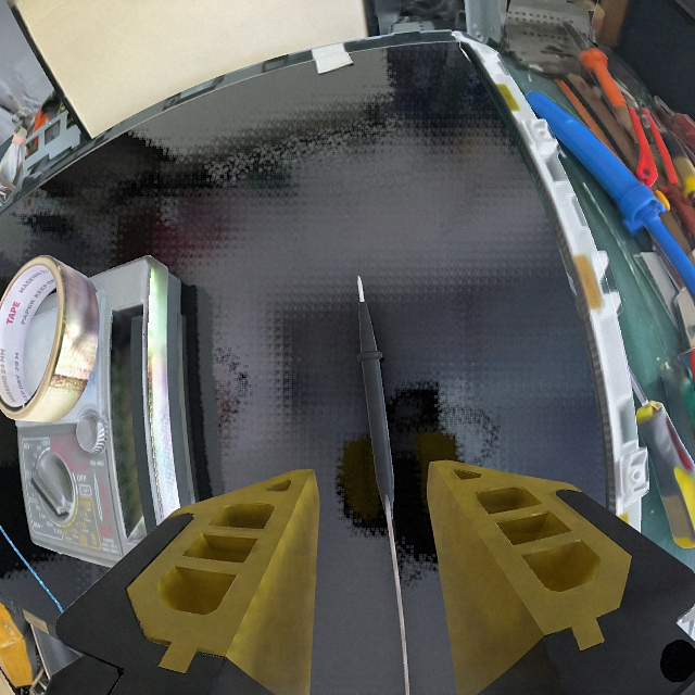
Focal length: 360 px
how much deeper in the frame is the point at x=13, y=491 than the black multimeter probe near x=371, y=384
(Unit: millimeters) Reply in plain English.
=> Measured from the camera, the point at x=13, y=491 sits behind the black multimeter probe near x=371, y=384 by 37 mm.
how much deeper in the frame is the red pliers near x=651, y=175 than the grey multimeter near x=136, y=467
(Unit: millimeters) Reply in plain English.
=> Measured from the camera, the red pliers near x=651, y=175 sits behind the grey multimeter near x=136, y=467 by 44 mm.
how much deeper in the frame is the blue desoldering pump near x=621, y=181 than the masking tape roll near x=83, y=321
(Unit: millimeters) Reply in plain English.
=> Measured from the camera, the blue desoldering pump near x=621, y=181 sits behind the masking tape roll near x=83, y=321 by 70 mm.
how much deeper in the frame is the point at x=606, y=72 than the point at x=36, y=392
(Unit: millimeters) Reply in plain English.
=> Measured from the camera, the point at x=606, y=72 sits behind the point at x=36, y=392 by 118 mm.
Estimate the camera's range to the point at x=357, y=514. (Unit: millimeters) Reply in plain English.
=> The point at x=357, y=514 appears at a camera distance of 150 mm.
